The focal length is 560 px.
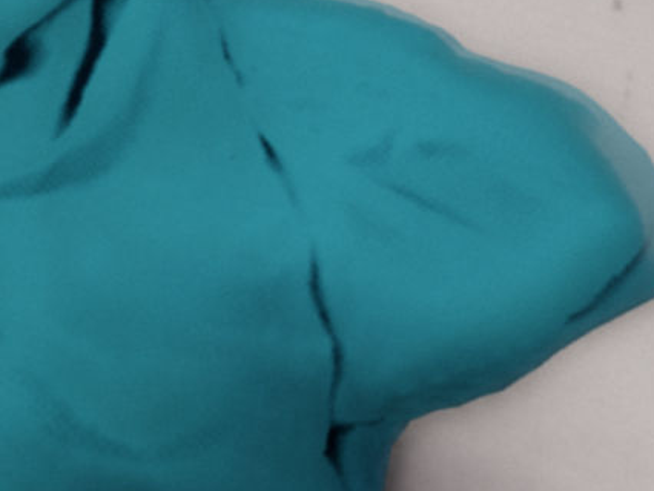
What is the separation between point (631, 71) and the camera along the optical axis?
164 millimetres

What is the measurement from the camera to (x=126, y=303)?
5.41 inches

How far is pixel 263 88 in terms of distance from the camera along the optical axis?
15.2cm

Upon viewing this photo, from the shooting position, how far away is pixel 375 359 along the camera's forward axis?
137 mm

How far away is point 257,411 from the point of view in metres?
0.13

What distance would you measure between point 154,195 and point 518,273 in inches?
3.74

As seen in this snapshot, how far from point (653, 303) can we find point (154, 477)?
0.425 feet

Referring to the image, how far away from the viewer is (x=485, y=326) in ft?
0.46

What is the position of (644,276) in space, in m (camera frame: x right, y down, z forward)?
(0.079, 0.007, 0.144)

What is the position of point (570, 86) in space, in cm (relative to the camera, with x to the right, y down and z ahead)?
(6.9, -4.6, 15.7)

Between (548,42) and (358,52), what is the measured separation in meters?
0.06

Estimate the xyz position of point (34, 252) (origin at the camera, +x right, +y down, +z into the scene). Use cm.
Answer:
(-7.4, 0.1, 13.9)

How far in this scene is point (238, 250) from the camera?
14.2 centimetres

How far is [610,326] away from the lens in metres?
0.15

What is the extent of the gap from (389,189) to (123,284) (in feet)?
0.24

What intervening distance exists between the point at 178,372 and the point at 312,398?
3.2cm

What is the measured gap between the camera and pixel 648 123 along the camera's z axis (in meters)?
0.16

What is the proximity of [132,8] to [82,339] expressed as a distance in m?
0.09
